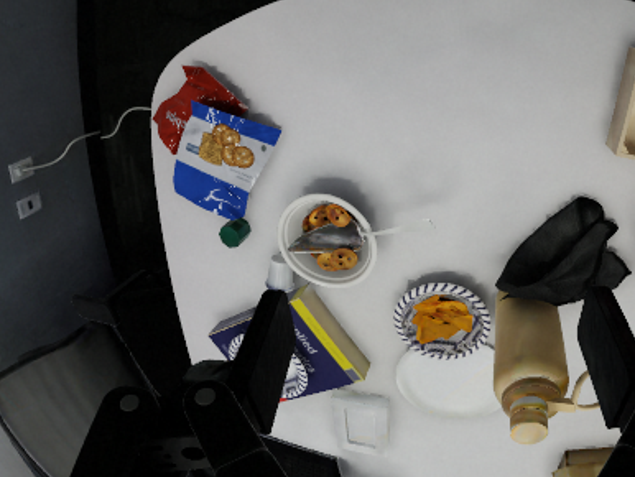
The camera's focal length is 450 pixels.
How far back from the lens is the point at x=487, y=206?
0.580 m
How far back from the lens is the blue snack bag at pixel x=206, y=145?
0.644 m
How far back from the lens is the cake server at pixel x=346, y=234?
0.628 m
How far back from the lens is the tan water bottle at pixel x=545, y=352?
0.453 m
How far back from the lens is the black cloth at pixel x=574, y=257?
0.515 m
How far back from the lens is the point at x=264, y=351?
0.113 m
